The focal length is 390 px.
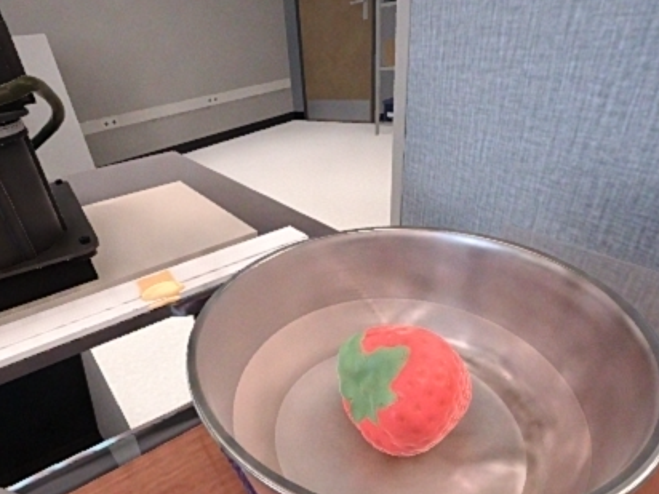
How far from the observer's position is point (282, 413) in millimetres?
137

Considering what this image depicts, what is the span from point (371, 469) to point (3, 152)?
0.25 m

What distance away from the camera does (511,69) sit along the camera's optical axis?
337mm

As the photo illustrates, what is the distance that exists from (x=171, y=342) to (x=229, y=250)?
1168 mm

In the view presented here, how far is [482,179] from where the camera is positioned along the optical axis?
38.5 cm

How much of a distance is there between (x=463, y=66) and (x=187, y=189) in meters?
0.29

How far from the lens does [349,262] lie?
0.16m

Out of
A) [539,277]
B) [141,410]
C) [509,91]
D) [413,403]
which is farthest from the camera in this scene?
[141,410]

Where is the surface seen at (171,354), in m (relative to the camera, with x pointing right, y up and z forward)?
(-0.540, -0.370, 1.253)

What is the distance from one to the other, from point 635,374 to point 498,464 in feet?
0.15

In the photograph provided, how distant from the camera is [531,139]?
33.0 cm

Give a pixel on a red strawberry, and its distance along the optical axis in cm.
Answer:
[379,376], 11.3 cm

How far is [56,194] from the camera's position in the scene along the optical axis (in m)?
0.34

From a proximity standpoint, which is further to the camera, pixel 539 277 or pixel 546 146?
pixel 546 146

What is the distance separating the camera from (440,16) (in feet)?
1.30

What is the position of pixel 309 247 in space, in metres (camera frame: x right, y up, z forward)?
(-0.009, -0.001, 0.155)

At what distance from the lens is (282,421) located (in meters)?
0.13

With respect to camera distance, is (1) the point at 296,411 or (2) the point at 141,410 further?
(2) the point at 141,410
